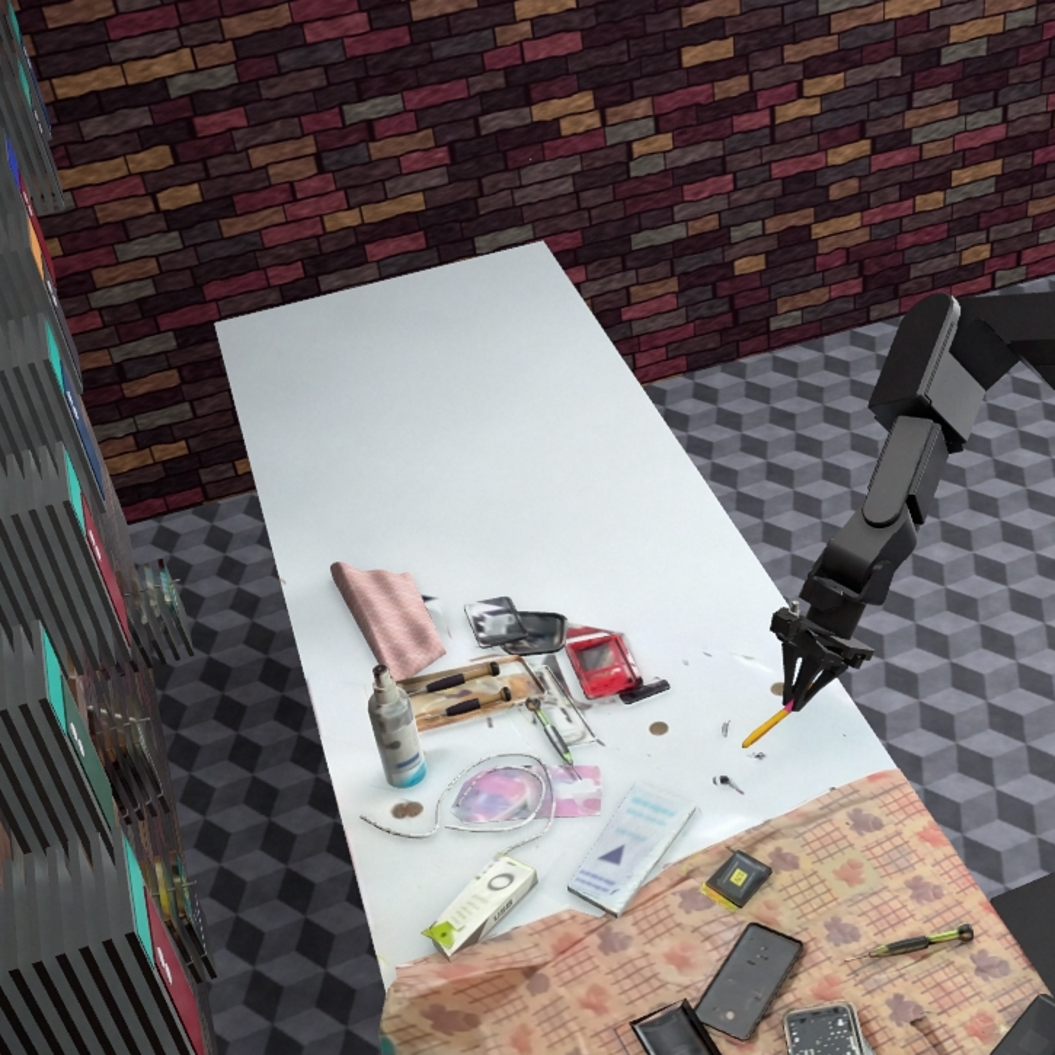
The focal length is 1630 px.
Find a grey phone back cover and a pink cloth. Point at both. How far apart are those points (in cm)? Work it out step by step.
Grey phone back cover: at (744, 991), depth ≈ 163.5 cm
Pink cloth: at (376, 607), depth ≈ 208.7 cm
Gap in the image plane ≈ 56.9 cm
Depth gap = 208.7 − 163.5 = 45.2 cm
Total distance = √(gap in the image plane² + depth gap²) = √(56.9² + 45.2²) = 72.7 cm
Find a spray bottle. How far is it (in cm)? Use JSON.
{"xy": [408, 755], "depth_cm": 185.9}
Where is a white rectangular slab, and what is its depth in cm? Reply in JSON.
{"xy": [635, 838], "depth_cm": 178.9}
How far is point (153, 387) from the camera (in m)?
3.399
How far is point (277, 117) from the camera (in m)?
3.141
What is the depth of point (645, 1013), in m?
1.628
